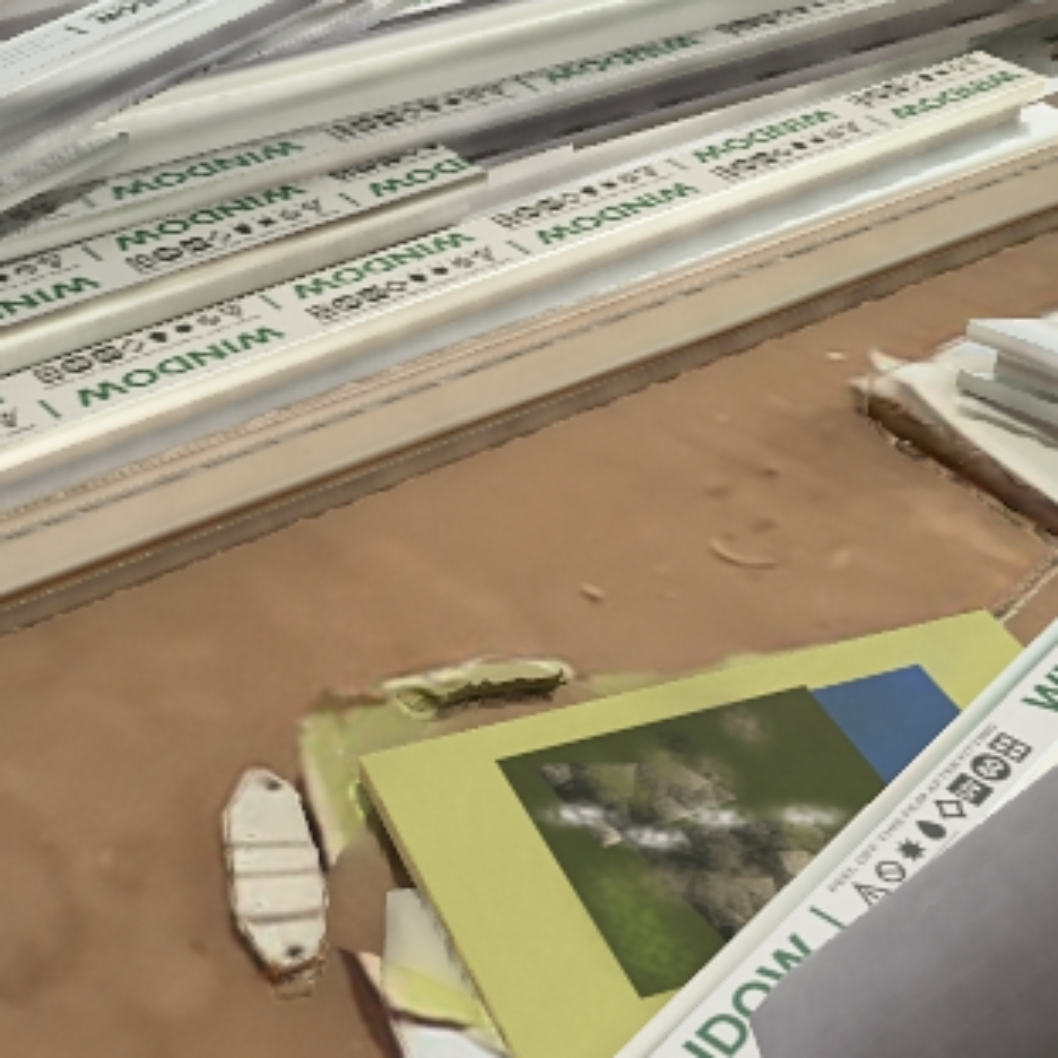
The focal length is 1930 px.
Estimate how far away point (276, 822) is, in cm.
75.0
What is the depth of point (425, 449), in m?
0.978
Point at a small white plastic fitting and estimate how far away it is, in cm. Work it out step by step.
Position in the image: (289, 941)
Edges: (234, 882), (322, 869)
Size in pixels = √((322 − 234)² + (882 − 869)²) = 89 px
Real size ≈ 3.4 cm
Distance = focal length × real size ÷ size in pixels = 1930 × 3.4 ÷ 89 = 73.7 cm
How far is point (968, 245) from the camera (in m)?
1.169
